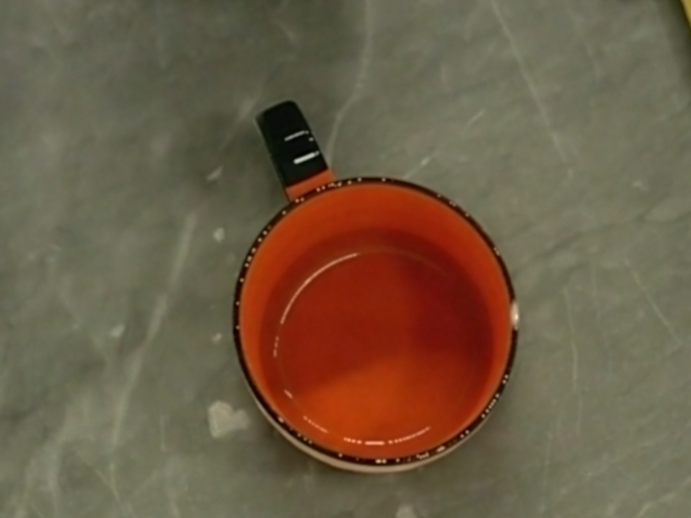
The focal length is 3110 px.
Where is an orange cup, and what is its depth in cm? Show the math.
Pixel: (364, 333)
Opposite edges: (358, 470), (391, 178)
Span in pixels = sqrt((391 - 358)^2 + (470 - 178)^2) = 294 px
True span: about 9.1 cm
Depth = focal length * true span / span in pixels = 3110 * 9.1 / 294 = 96.3 cm
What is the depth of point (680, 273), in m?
1.05
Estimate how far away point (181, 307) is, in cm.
104.0
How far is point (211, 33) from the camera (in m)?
1.05
